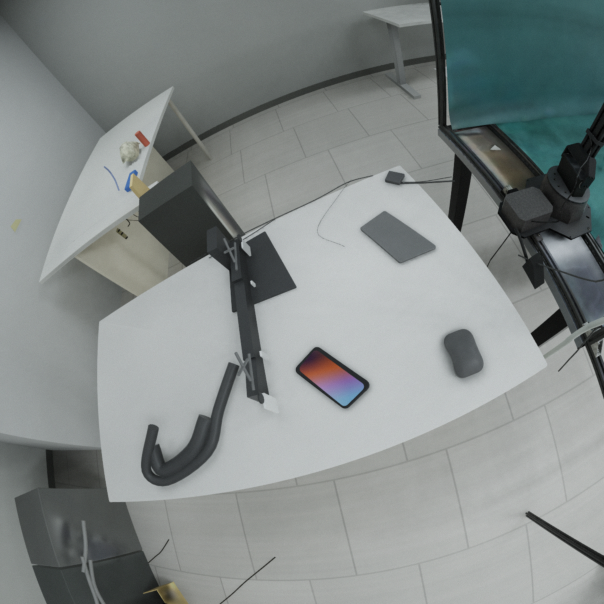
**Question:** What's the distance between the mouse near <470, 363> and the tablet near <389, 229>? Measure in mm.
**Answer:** 369 millimetres.

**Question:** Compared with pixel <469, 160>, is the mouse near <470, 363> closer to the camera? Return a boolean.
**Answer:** True

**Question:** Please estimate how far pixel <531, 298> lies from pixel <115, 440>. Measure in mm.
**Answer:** 1783 millimetres.

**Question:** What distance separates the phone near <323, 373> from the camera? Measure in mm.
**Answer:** 599 millimetres.

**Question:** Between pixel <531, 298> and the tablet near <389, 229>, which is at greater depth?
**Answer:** Pixel <531, 298>.

